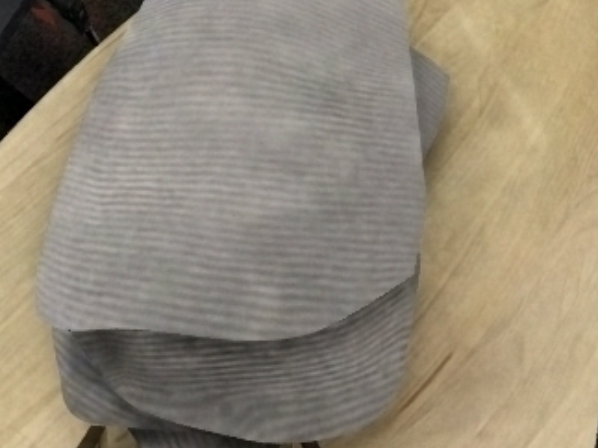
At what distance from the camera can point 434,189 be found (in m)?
0.193

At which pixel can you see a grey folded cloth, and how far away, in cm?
(215, 174), 13.7 cm

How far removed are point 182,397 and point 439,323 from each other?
0.125 m

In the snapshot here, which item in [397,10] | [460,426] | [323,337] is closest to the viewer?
[323,337]

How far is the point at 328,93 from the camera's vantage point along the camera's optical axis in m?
0.143

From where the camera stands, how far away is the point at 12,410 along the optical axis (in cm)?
14.9

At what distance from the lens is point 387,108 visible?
0.478ft

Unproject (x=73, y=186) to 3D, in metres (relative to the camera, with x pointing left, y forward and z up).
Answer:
(0.084, 0.137, 0.014)

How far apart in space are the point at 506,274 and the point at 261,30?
0.542ft

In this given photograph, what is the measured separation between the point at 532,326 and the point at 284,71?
0.183m

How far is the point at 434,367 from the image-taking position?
188 millimetres

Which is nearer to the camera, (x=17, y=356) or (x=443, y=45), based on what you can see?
(x=17, y=356)

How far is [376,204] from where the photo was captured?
136 mm

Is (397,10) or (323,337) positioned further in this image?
(397,10)

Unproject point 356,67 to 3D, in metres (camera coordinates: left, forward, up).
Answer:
(-0.023, 0.148, 0.058)

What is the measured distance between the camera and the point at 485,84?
0.204 meters

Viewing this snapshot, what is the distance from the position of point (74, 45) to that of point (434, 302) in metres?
1.185

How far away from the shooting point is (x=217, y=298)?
4.72 inches
